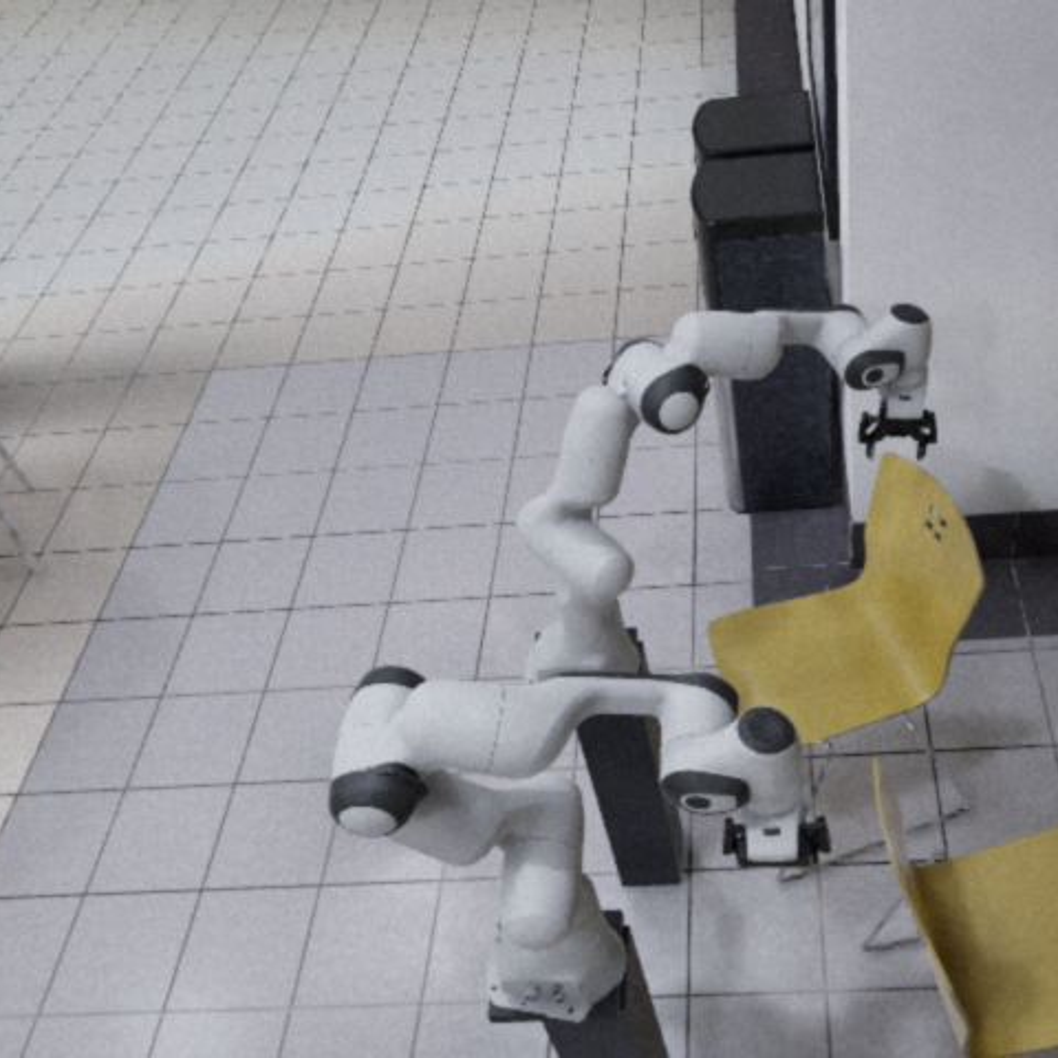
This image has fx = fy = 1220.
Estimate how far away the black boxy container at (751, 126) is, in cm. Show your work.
True size ~ 32.8 cm
Edges: (692, 136), (813, 117)
Size in the image = sqrt((813 - 692)**2 + (136 - 117)**2) = 122 px
Distance = focal length * true size / size in the image = 1220 * 32.8 / 122 = 328.0 cm
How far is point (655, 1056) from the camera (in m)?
2.218
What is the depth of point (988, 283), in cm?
278.5
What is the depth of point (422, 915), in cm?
286.4
